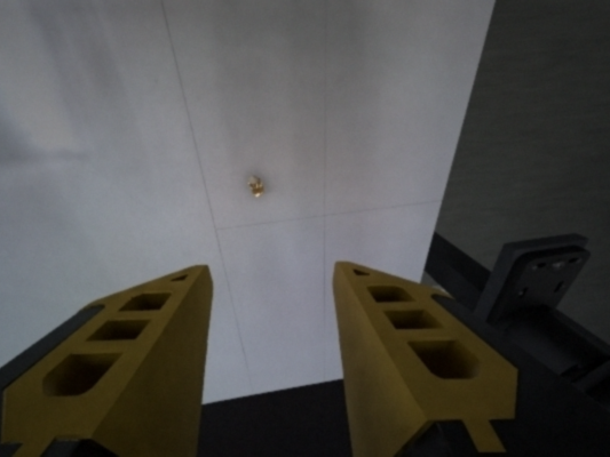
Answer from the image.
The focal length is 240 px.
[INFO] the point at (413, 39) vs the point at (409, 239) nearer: The point at (413, 39).
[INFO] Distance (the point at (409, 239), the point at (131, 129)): 0.242 m.
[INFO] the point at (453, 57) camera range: 0.173 m.
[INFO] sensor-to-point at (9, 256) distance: 0.163 m.
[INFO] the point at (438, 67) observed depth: 0.174 m.
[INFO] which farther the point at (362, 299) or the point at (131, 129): The point at (131, 129).
